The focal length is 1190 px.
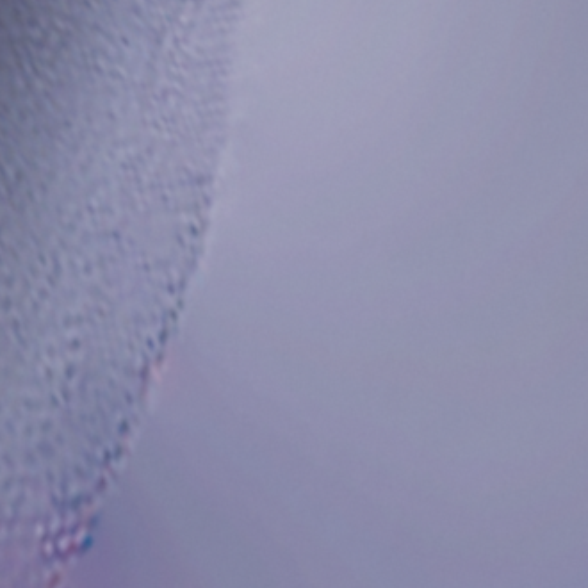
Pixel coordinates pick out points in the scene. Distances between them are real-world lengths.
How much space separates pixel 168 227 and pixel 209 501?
4.2 cm

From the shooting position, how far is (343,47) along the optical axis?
0.630ft

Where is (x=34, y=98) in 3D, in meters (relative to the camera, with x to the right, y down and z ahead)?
(-0.038, -0.029, 0.174)

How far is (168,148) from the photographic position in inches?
7.11

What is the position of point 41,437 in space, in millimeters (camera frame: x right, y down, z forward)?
(-36, 21, 168)

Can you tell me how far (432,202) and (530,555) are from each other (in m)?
0.057

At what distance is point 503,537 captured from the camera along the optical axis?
0.608 feet

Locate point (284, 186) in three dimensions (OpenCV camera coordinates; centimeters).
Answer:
(-0.2, -1.7, 18.6)

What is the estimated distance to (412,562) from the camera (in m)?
0.183

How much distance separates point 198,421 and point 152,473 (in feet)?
0.034

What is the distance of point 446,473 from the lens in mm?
185

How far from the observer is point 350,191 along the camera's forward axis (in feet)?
0.618

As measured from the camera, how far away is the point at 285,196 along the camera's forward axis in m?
0.186

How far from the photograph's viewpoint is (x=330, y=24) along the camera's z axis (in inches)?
7.57

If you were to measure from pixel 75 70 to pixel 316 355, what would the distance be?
0.185ft

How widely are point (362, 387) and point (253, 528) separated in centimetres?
2.7

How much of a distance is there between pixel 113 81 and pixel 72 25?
0.40 inches

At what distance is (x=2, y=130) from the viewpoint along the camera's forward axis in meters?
0.170
